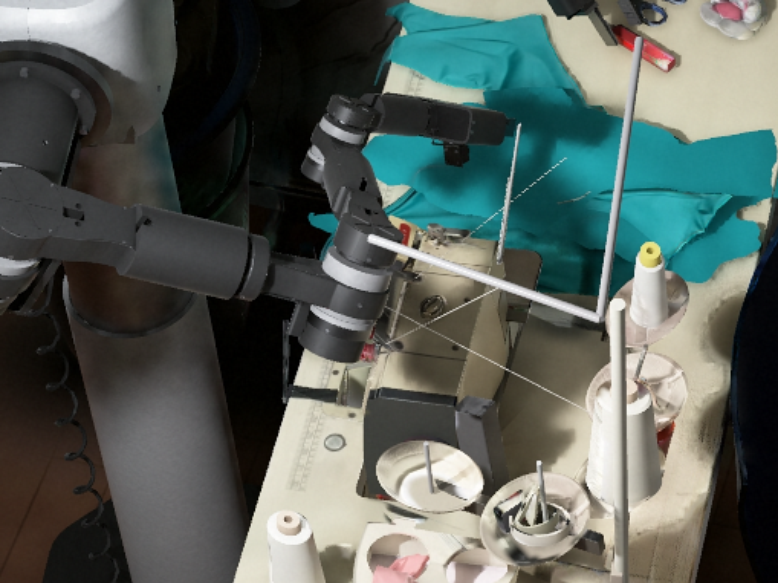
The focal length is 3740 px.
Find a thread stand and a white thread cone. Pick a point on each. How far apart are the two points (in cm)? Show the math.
Thread stand: pixel (436, 464), depth ≈ 437.6 cm
White thread cone: pixel (288, 560), depth ≈ 443.6 cm
Gap across the image ≈ 21.3 cm
Depth gap = 443.6 − 437.6 = 6.0 cm
Straight-line distance = √(gap across the image² + depth gap²) = √(21.3² + 6.0²) = 22.1 cm
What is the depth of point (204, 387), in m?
4.899
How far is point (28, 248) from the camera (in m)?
4.044
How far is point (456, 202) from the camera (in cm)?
489.5
